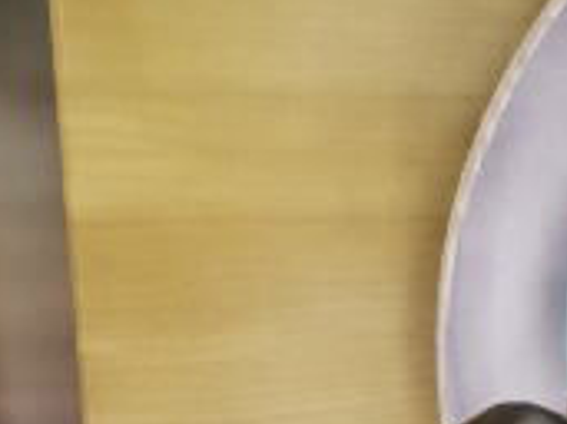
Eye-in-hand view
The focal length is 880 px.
What is the distance between point 452,94 and point 104,157, measured point to point?
A. 0.035 metres
B. 0.072 metres
B
how far is it point 409,273 to point 313,183
A. 0.019 metres
B. 0.030 metres
B
what depth is point 104,157 at
A. 0.437 metres
B. 0.287 metres
C. 0.189 metres
D. 0.124 metres
C
How far does the camera sit from point 419,207?
A. 0.196 metres
B. 0.368 metres
A
Is point 313,183 at less than 0.13 metres from the camera?
A. No
B. Yes
A
what is distance between point 396,41 and point 419,207
A. 0.037 metres
B. 0.073 metres
C. 0.146 metres
A
